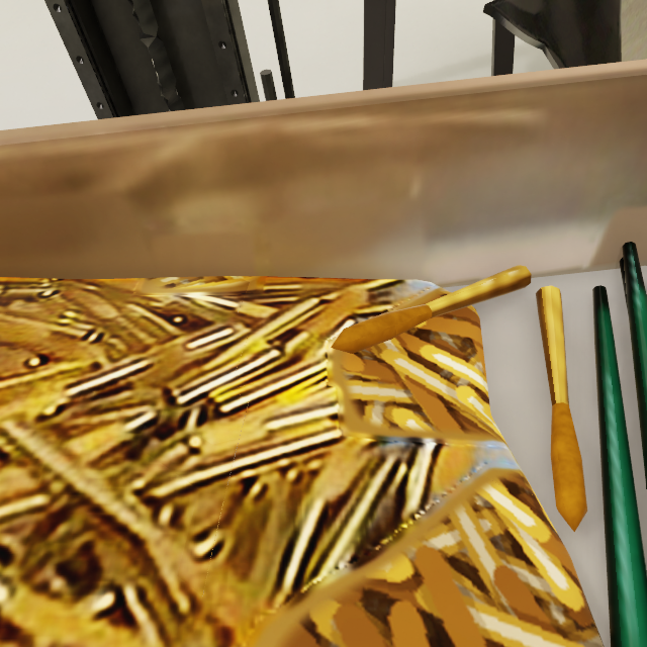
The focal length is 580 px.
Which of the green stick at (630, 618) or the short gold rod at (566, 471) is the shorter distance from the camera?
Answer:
the green stick
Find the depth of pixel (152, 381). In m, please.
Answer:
0.121 m
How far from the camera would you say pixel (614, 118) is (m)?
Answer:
0.138 m
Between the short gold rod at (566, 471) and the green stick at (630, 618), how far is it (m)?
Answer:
0.029 m
